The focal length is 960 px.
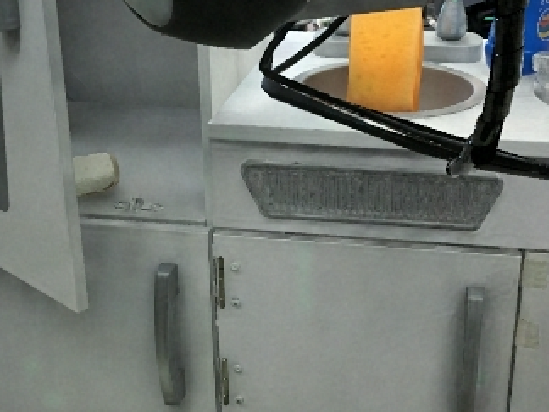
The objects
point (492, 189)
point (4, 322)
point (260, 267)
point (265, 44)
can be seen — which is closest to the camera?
point (492, 189)

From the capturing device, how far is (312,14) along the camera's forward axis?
0.468 m

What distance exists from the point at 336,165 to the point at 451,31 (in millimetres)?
234

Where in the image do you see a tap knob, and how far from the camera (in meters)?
(444, 29), 0.868 meters

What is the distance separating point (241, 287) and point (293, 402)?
0.114 meters

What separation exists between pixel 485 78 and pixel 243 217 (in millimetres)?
247

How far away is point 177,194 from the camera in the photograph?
0.813 meters

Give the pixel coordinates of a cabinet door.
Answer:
[322,356]

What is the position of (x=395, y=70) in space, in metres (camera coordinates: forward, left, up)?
(0.730, -0.093, 0.104)

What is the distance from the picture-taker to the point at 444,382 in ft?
2.513

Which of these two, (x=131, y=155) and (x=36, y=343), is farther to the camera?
(x=131, y=155)

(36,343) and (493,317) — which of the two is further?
(36,343)

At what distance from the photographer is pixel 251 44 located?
357 mm

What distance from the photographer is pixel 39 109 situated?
592mm

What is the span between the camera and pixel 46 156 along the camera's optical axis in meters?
0.603

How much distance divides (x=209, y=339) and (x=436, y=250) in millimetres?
205

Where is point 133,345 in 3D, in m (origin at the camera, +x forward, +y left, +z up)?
(0.808, 0.118, -0.116)

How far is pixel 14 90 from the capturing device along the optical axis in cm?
60.8

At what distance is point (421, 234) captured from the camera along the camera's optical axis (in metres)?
0.720
